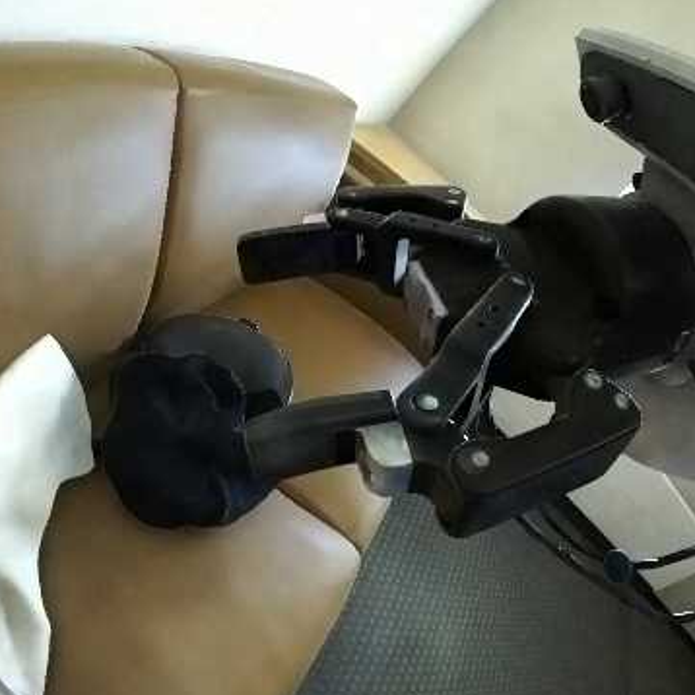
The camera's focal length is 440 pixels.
the black cloth at <187, 406> depth value:
0.488 m.
the point at <402, 82> vs the point at <418, 385> closest:
The point at <418, 385>.
depth excess of the point at <435, 587> over the point at <88, 204>:
0.816 m.
true distance the point at <418, 385> to the point at <408, 579>:
1.258 m.
deeper of the point at <125, 513> and the point at <511, 647>:
The point at <511, 647>.
distance from camera to the point at <408, 579>:
1.159 m.
